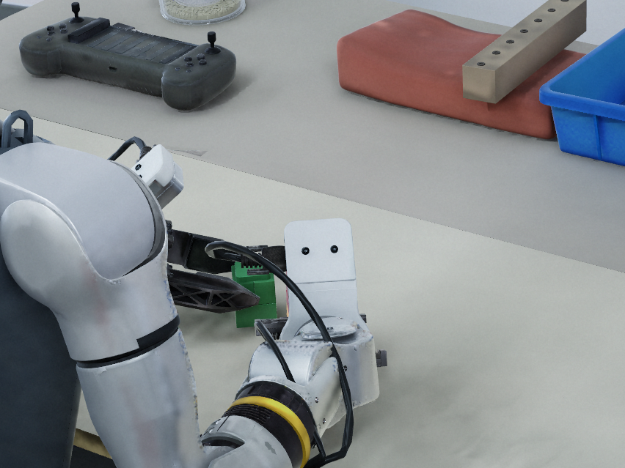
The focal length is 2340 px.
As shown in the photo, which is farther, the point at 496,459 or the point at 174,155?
the point at 174,155

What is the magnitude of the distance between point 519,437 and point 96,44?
2.525ft

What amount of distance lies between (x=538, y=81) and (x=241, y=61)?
33.0 cm

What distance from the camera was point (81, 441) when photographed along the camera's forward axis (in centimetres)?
168.7

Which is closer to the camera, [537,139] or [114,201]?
[114,201]

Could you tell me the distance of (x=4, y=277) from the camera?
4.496ft

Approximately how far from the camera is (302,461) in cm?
147.5

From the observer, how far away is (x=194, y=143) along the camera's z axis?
2.109 meters

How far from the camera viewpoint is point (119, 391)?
4.447 ft

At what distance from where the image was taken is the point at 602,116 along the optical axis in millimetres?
1994

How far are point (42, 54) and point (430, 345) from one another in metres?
0.645

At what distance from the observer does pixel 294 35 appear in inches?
91.41

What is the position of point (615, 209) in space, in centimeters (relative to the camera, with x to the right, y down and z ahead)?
(25.1, -2.0, 194.2)

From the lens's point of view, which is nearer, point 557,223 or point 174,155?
point 557,223

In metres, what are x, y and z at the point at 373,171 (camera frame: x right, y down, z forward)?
(0.053, -0.055, 2.036)

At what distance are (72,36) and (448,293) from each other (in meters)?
0.584

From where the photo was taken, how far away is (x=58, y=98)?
7.270ft
